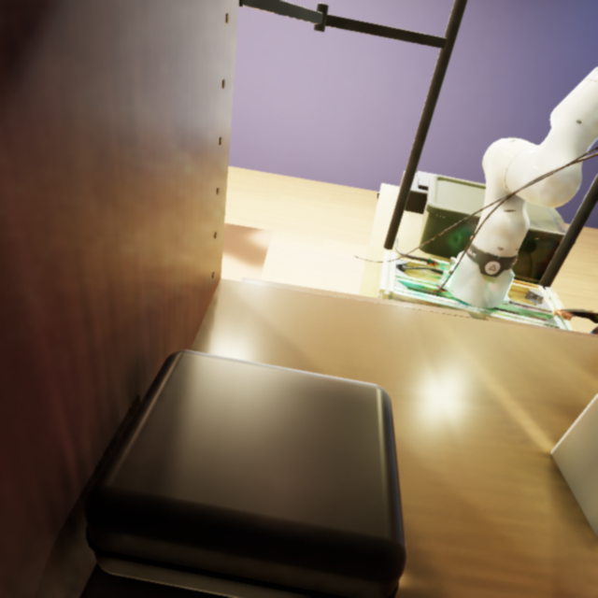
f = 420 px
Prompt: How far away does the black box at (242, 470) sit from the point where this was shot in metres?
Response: 0.135 meters

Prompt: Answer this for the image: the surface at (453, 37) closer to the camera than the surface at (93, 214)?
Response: no

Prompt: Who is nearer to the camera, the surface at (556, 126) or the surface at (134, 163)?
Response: the surface at (134, 163)

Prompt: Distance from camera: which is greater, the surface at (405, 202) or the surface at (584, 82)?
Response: the surface at (405, 202)

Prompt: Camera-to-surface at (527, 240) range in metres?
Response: 1.304 meters

